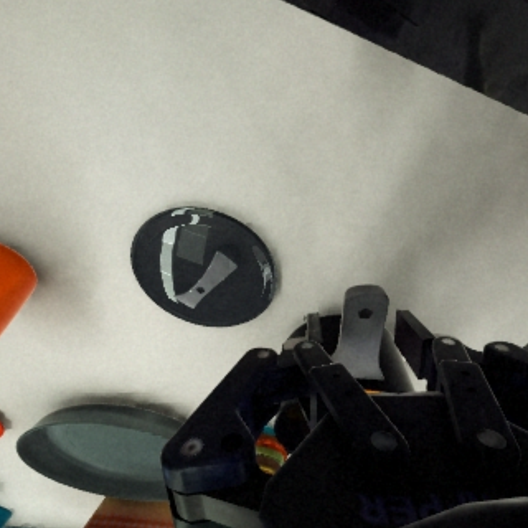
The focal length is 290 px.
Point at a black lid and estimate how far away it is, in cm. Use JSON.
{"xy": [192, 258], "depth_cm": 20.4}
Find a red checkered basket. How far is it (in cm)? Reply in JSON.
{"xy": [104, 527], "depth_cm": 43.3}
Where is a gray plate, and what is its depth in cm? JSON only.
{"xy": [58, 452], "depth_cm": 41.2}
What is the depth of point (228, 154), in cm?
17.2
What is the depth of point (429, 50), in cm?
72.1
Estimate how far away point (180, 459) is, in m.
0.07
